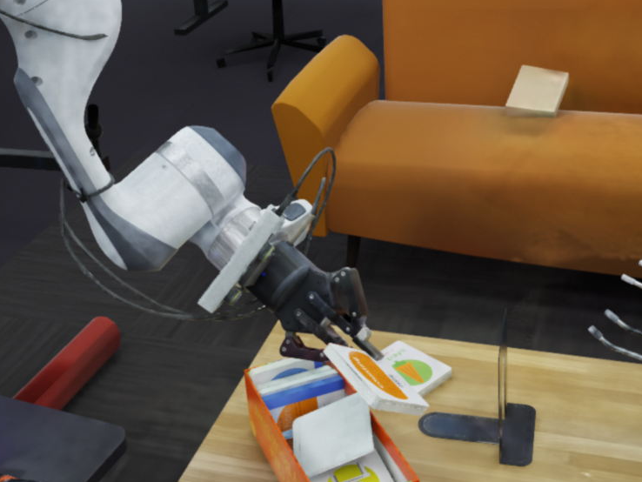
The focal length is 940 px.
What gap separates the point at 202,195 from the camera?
102.1 cm

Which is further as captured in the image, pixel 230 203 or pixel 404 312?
pixel 404 312

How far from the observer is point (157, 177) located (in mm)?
1011

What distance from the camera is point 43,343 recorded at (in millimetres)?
2736

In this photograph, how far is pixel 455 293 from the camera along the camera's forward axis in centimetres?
285.2

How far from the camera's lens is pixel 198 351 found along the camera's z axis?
2.657m

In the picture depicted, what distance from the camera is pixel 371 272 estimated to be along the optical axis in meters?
2.989

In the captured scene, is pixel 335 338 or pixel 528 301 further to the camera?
pixel 528 301

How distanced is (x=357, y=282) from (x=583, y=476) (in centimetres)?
35.2

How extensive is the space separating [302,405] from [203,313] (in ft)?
5.708

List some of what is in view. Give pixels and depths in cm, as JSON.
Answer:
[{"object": "white book", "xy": [315, 430], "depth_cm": 107.7}, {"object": "black bookend", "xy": [518, 428], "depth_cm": 117.0}]

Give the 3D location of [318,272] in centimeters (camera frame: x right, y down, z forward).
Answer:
(-0.3, 3.6, 107.6)

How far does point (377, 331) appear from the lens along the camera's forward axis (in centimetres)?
137.9

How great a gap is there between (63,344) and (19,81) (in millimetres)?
1915

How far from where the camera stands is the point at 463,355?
1316 millimetres

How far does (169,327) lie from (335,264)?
0.595 metres

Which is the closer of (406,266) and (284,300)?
(284,300)

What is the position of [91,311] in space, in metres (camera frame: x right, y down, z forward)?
(-0.700, 0.217, 2.873)
